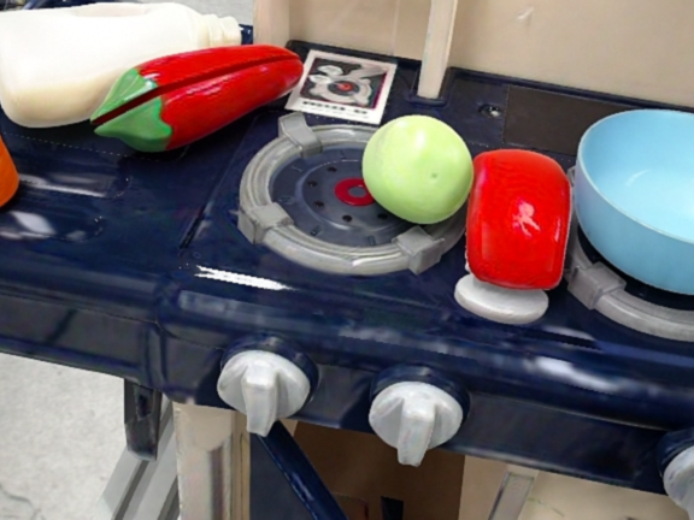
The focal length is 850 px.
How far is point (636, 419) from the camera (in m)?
0.246
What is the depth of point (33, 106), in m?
0.292
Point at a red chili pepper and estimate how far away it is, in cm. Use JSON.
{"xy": [195, 114], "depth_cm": 29.0}
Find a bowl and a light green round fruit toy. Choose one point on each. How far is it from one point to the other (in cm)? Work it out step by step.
Bowl: at (689, 228), depth ≈ 28.7 cm
Light green round fruit toy: at (411, 166), depth ≈ 25.1 cm
Difference in the image plane ≈ 9.7 cm
Depth difference = 28.7 - 25.1 = 3.6 cm
Total distance = √(difference in the image plane² + depth difference²) = √(9.7² + 3.6²) = 10.3 cm
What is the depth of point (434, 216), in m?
0.261
